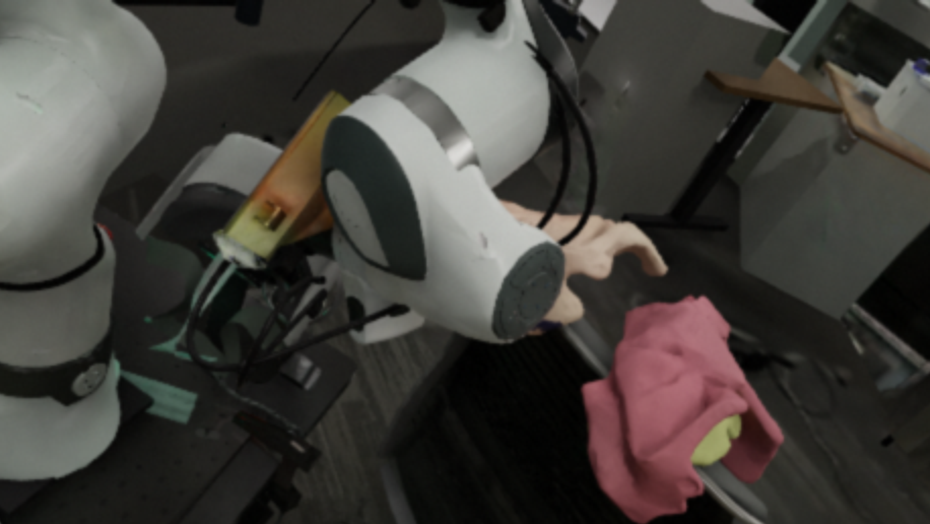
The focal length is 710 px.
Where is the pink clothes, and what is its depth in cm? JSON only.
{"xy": [687, 386], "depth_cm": 55.8}
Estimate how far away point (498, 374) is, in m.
0.973
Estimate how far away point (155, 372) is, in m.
0.801
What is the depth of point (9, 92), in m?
0.403
